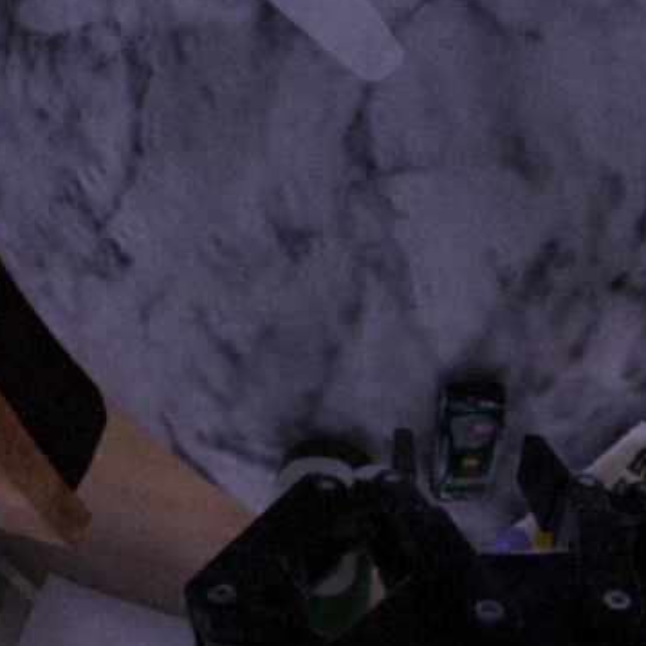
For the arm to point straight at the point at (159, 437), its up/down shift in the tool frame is 11mm down.
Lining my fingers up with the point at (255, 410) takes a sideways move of 89mm left.
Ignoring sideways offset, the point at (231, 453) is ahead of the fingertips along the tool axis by 31mm.
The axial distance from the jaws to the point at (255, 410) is 19mm.
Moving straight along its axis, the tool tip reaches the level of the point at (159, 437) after 30mm.
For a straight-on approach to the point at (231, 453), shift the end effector 108mm left and 19mm down.
